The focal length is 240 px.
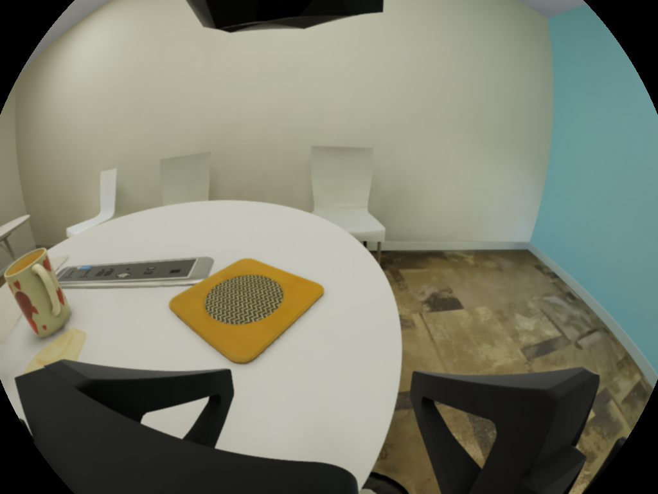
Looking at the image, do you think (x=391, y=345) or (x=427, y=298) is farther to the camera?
(x=427, y=298)

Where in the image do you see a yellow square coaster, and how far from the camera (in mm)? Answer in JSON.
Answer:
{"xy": [240, 316], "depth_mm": 248}

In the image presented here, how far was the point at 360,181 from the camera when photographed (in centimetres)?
158.7

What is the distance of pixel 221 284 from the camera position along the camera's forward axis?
0.300m

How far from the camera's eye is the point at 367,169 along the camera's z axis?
1564 mm

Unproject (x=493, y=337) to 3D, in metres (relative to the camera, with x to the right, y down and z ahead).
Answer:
(0.921, 0.505, 1.085)

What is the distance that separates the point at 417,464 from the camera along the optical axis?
0.563 metres

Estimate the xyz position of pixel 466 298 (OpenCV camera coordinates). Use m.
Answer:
(0.909, 0.343, 1.420)

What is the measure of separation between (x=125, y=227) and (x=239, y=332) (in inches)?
21.91

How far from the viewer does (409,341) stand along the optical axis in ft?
3.686

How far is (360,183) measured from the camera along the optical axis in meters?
1.590

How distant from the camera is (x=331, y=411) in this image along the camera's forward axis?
158 mm

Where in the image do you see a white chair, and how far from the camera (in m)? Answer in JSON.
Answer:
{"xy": [337, 202], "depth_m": 1.623}

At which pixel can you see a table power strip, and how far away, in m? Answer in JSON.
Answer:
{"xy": [193, 269], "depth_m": 0.327}

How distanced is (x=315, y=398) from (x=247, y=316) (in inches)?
4.73

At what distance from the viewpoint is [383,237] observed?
1251mm

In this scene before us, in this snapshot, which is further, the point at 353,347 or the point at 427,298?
the point at 427,298

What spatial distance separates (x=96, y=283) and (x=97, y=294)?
0.035 m

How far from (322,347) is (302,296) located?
0.081 metres

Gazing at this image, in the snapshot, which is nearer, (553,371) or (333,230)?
(553,371)
